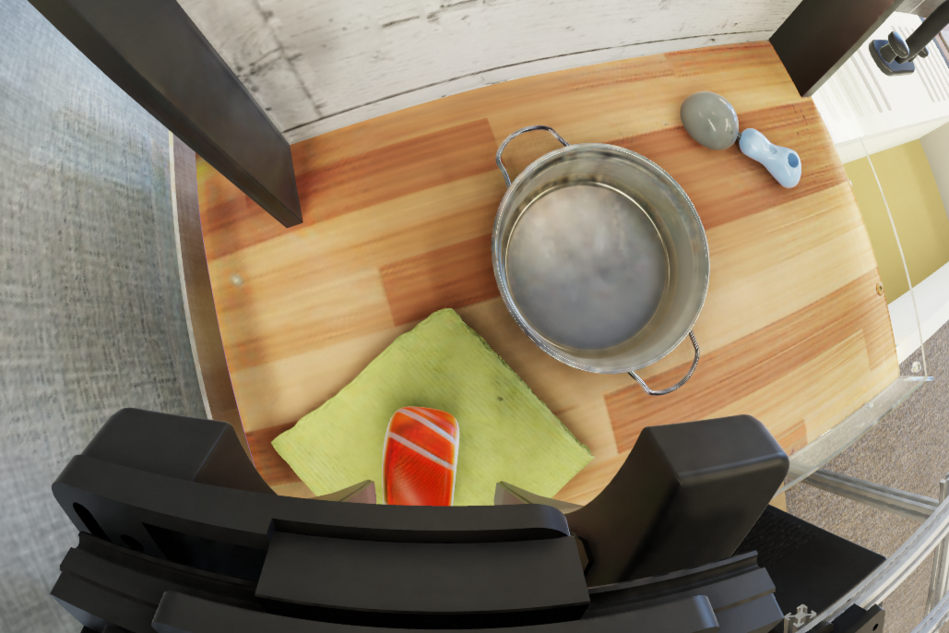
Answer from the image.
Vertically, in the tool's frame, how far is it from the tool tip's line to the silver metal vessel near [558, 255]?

up by 6.0 centimetres

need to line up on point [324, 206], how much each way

left by 5.5 centimetres / up by 7.8 centimetres

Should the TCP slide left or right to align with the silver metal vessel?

right

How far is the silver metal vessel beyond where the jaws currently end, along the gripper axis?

8.3 centimetres

